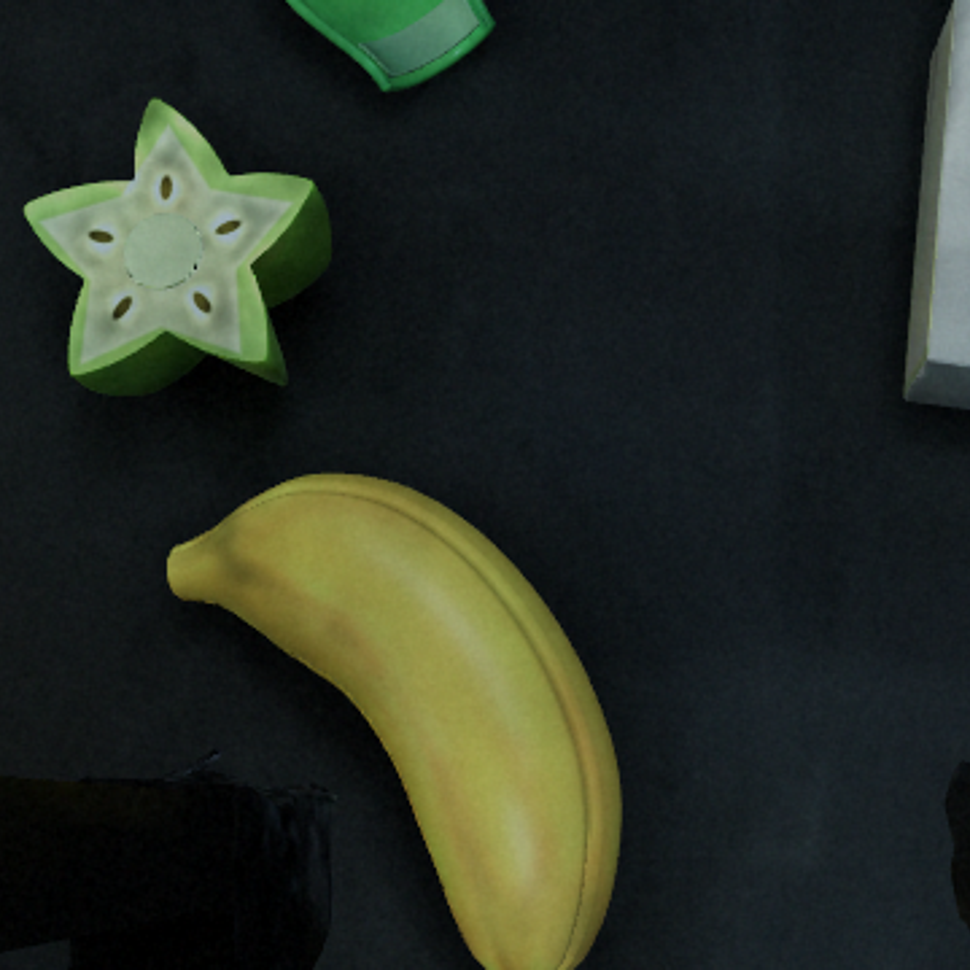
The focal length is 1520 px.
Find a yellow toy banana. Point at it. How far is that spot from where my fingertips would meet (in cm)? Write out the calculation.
Where the fingertips would meet: at (641, 819), depth ≈ 15.4 cm
Yellow toy banana: at (408, 569), depth ≈ 22.7 cm
Ahead = object depth − fingertip depth = 22.7 − 15.4 = 7.3 cm
Right of the fingertips ≈ -3.5 cm
Down from the fingertips ≈ -2.1 cm
Total distance = √(ahead² + right² + down²) = √(7.3² + (-3.5)² + (-2.1)²) = 8.4 cm
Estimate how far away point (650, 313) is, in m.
0.27
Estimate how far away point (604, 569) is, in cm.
26.1
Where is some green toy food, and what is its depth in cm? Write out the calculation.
Position in the image: (176, 224)
Opposite edges: (54, 253), (330, 232)
Apparent span = √((330 − 54)² + (253 − 232)²) = 277 px
Real span ≈ 4.4 cm
Depth = focal length × real span / apparent span = 1520 × 4.4 / 277 = 24.1 cm
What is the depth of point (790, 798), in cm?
25.1
